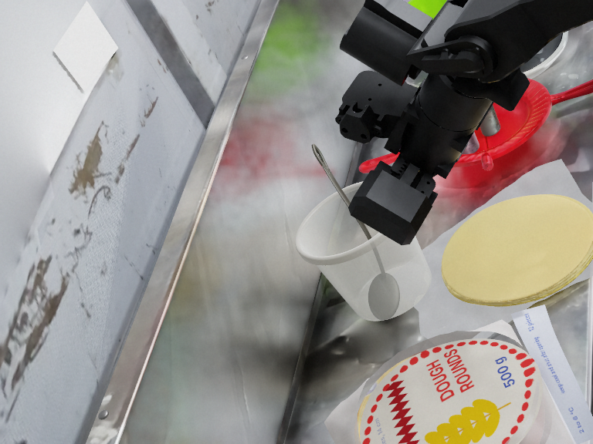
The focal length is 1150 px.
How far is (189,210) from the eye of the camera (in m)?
0.95

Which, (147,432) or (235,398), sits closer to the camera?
(147,432)

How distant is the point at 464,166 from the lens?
1.33 metres

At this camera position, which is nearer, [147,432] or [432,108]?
[147,432]

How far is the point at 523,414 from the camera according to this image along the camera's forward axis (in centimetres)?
90.8

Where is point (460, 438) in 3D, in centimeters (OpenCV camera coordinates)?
(13.0, 17.3, 91.6)

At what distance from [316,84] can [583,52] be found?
0.34 m

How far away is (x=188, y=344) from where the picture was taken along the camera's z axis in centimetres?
90.0

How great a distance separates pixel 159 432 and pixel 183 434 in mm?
46

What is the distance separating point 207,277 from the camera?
37.37 inches

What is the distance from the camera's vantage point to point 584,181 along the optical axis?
47.63 inches

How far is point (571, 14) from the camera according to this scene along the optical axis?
2.663 ft

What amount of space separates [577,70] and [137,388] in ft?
2.55

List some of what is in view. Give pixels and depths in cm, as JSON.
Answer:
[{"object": "metal spoon", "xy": [333, 181], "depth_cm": 119.0}, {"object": "yellow dough round", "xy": [536, 248], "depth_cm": 114.1}]

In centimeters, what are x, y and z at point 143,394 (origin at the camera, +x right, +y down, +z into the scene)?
(-10.8, 12.2, 81.5)

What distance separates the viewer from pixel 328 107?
52.77 inches

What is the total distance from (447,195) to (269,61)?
0.28 metres

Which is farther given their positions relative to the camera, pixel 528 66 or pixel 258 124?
pixel 528 66
